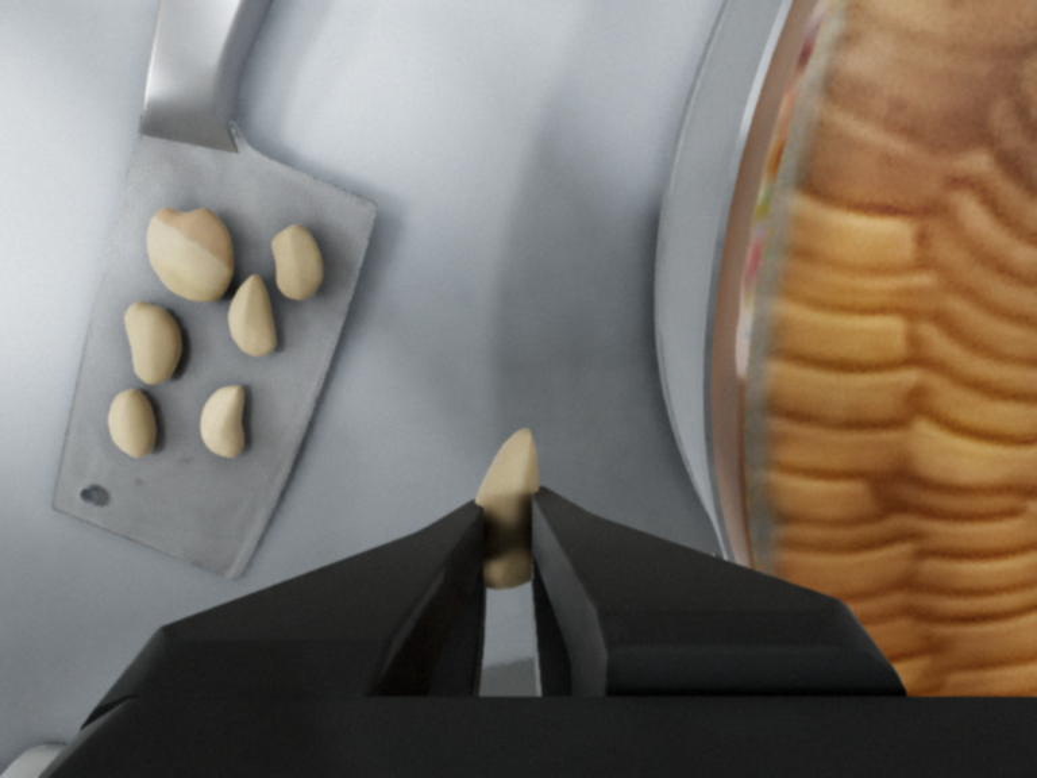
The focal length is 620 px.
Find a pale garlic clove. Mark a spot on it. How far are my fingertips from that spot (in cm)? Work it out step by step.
Where the fingertips would meet: pixel (508, 524), depth ≈ 12.0 cm
Pale garlic clove: pixel (494, 492), depth ≈ 10.5 cm
Ahead = object depth - fingertip depth = 10.5 - 12.0 = -1.5 cm
Right of the fingertips ≈ -0.2 cm
Down from the fingertips ≈ -0.9 cm
Straight-line distance = √(ahead² + right² + down²) = √((-1.5)² + (-0.2)² + (-0.9)²) = 1.8 cm
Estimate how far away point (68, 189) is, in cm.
23.6
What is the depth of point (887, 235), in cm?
12.1
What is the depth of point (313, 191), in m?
0.228
